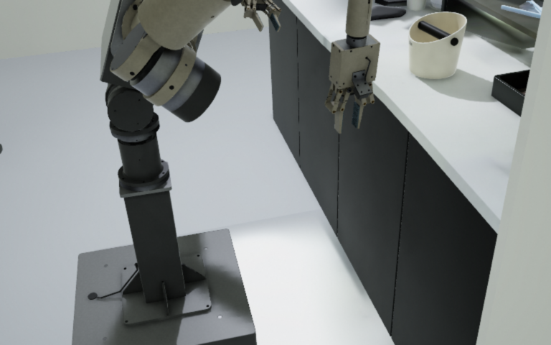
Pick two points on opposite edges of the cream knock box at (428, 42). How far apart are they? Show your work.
Actual span ≈ 14.2 cm
Endpoints: (408, 38), (460, 49)
Span in pixels = √((460 − 408)² + (49 − 38)²) = 53 px
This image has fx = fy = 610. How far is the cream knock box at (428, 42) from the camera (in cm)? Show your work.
Depth = focal length × actual span / span in pixels = 610 × 14.2 / 53 = 163.4 cm
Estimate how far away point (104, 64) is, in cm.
132.2
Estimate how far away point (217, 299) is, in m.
1.824
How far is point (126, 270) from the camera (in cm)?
193.4
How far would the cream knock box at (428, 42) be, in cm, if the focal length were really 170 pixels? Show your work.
Depth = focal length × actual span / span in pixels = 170 × 14.2 / 53 = 45.5 cm
